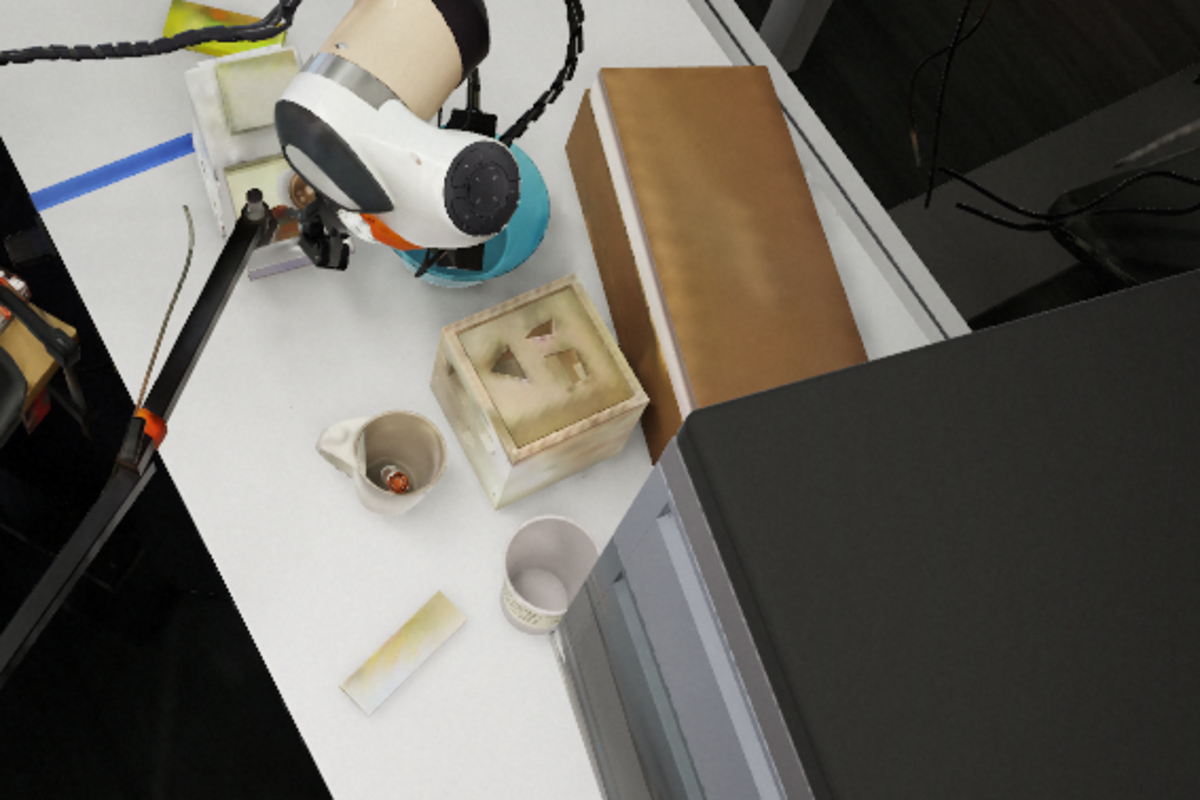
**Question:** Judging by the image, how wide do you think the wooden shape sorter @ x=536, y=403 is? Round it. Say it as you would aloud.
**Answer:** twelve centimetres

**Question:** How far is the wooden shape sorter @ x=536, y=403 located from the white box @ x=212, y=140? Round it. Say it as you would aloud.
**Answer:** forty centimetres

